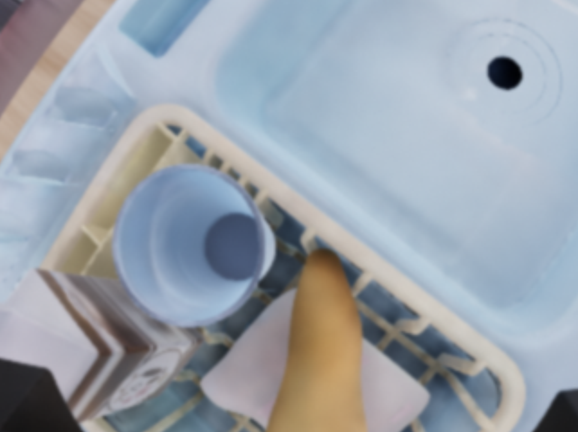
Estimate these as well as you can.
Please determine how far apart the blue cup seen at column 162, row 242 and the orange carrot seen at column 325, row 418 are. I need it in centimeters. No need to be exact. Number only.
9

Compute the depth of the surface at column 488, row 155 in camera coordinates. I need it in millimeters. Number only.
215

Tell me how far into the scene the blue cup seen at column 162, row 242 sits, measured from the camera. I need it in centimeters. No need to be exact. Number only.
17

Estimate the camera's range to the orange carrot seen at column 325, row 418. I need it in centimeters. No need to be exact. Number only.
16

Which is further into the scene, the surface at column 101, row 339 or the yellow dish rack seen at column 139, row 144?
yellow dish rack seen at column 139, row 144

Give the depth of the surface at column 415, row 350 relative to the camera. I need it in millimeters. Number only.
206

